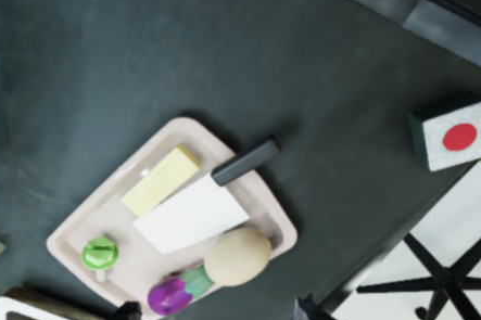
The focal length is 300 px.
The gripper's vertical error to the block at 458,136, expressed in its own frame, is 0.054 m up.
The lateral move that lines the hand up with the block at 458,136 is 0.152 m right.
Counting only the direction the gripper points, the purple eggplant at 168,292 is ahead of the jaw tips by 0.129 m.
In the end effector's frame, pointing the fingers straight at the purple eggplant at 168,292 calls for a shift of 0.044 m left and 0.106 m down.
